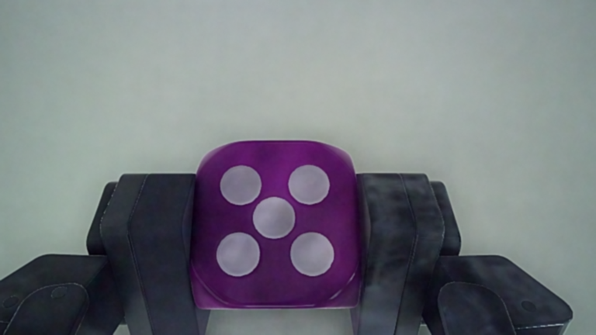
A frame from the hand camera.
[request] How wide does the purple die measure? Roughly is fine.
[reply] 3 centimetres
